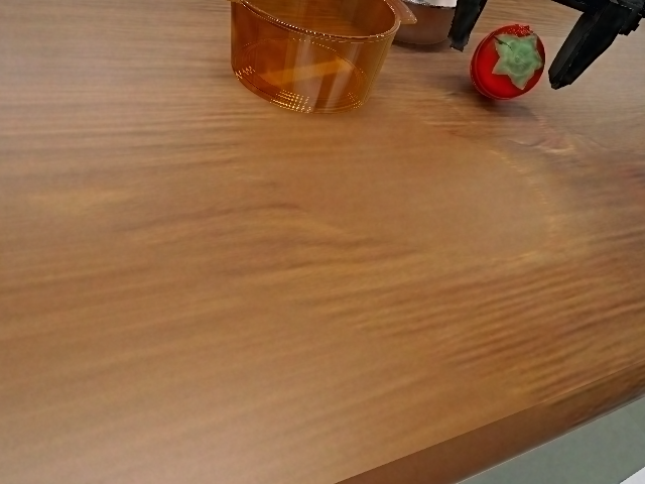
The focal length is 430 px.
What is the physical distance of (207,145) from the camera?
0.183 metres

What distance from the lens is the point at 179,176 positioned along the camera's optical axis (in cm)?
16.7

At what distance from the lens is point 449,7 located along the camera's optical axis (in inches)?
10.98

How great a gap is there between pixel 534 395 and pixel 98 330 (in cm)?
13.3

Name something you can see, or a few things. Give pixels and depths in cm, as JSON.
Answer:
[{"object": "red strawberry", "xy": [506, 52], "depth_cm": 23.8}]

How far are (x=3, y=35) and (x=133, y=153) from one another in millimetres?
102

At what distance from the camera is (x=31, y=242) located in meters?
0.134

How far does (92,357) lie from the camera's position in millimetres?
116

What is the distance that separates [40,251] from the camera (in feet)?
0.436

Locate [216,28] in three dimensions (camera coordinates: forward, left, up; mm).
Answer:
(253, 62, 124)

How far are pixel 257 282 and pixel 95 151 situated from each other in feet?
0.277

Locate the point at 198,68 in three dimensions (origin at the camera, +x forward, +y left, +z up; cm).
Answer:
(22.1, 6.3, 8.8)

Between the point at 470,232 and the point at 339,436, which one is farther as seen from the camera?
the point at 470,232

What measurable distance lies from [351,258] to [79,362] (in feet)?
0.297

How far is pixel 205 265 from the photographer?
0.143 metres

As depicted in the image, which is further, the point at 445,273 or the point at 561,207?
the point at 561,207

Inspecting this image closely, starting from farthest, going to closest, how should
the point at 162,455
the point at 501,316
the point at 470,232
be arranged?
1. the point at 470,232
2. the point at 501,316
3. the point at 162,455

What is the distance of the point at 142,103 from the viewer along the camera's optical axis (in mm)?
192
